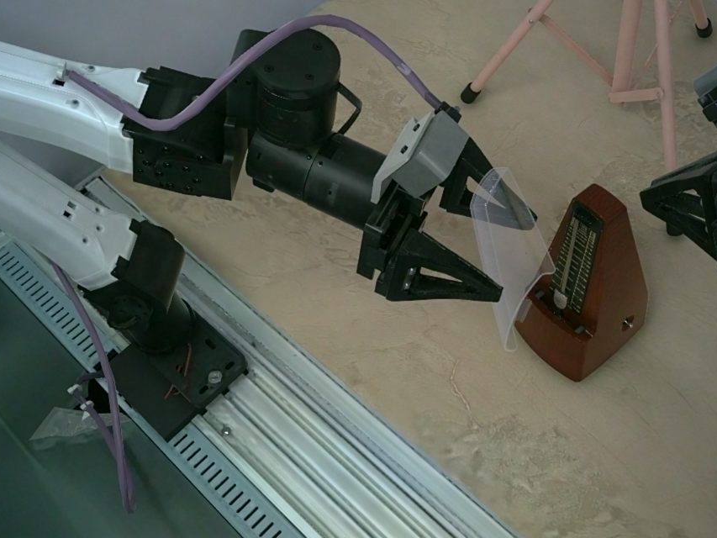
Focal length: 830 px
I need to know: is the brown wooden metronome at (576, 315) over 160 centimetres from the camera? No
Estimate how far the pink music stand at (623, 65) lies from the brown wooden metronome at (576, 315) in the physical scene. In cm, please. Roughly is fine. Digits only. 31
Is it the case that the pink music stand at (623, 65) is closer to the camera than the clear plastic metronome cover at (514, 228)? No
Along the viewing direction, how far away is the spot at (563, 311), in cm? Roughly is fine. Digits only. 78
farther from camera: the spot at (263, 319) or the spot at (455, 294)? spot at (263, 319)
